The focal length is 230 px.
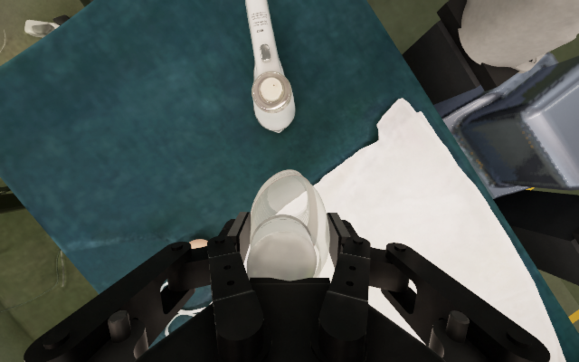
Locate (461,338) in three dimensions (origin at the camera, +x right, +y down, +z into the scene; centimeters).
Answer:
(5.2, 4.7, 6.9)

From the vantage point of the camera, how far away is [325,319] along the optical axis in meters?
0.059

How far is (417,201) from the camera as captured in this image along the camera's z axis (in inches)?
16.94

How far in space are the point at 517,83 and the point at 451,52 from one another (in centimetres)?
23.9

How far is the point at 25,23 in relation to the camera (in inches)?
42.81

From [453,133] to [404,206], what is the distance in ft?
1.064

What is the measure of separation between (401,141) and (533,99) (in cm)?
27.8

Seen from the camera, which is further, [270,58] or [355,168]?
[355,168]

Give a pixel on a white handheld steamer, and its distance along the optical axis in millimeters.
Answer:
[259, 26], 316 millimeters

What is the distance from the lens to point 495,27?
0.350 metres

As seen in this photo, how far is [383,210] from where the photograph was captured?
1.409 ft

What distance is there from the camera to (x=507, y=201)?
646 mm

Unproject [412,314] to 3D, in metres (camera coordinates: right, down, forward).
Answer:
(0.050, 0.054, 0.093)

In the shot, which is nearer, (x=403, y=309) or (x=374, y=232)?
(x=403, y=309)

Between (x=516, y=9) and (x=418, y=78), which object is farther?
(x=418, y=78)

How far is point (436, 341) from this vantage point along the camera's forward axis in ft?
0.235

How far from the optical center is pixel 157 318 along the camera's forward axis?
0.088 m

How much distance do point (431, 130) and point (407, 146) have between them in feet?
0.191
